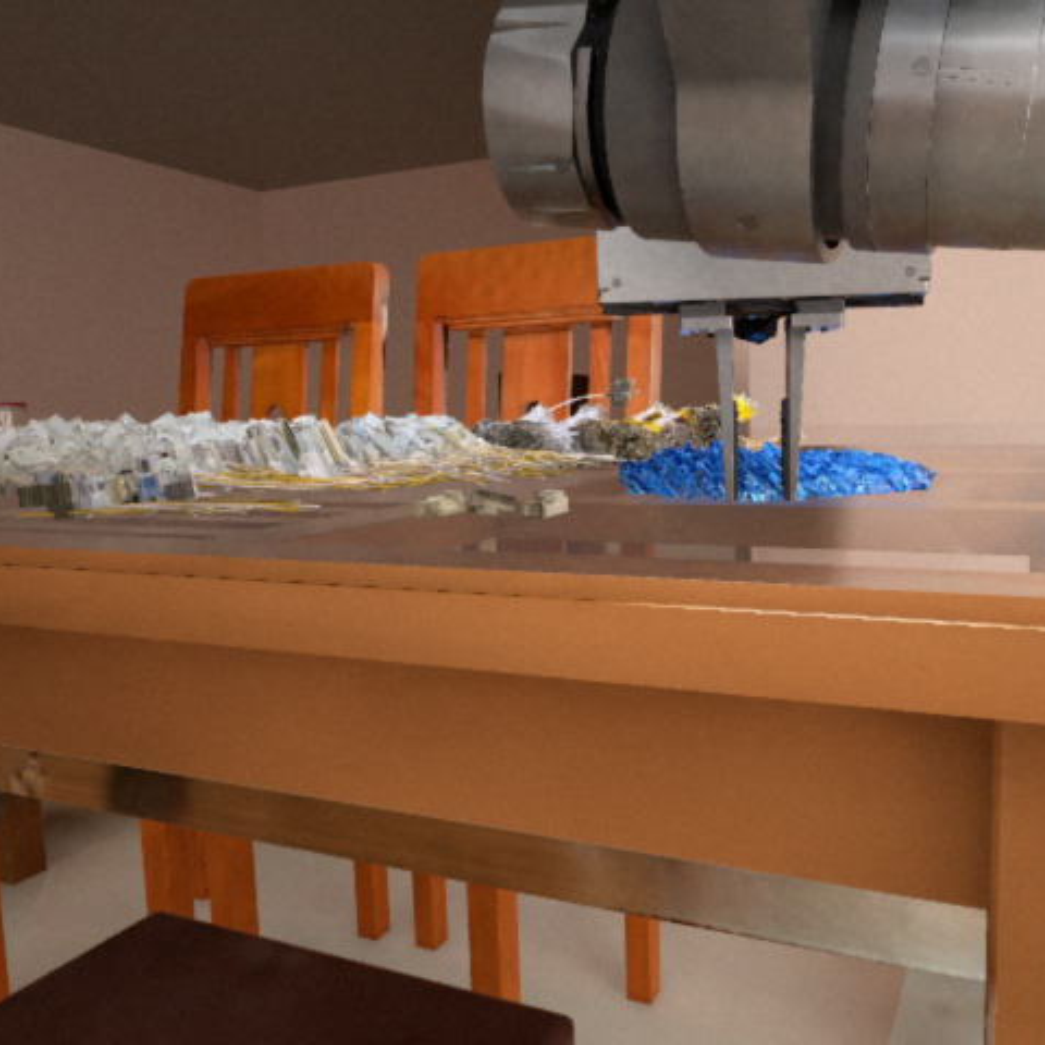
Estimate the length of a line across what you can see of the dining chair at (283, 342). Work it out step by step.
True size: about 22.4 cm
Endpoints: (280, 407), (287, 267)
Size in pixels = sqrt((287 - 280)^2 + (407 - 267)^2) = 140 px
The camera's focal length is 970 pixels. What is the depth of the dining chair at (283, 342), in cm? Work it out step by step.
Depth = focal length * true size / size in pixels = 970 * 22.4 / 140 = 155.2 cm
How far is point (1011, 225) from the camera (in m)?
0.225
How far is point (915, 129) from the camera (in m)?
0.214
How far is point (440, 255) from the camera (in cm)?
145.8
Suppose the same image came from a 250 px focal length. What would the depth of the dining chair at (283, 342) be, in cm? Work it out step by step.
Depth = focal length * true size / size in pixels = 250 * 22.4 / 140 = 40.0 cm
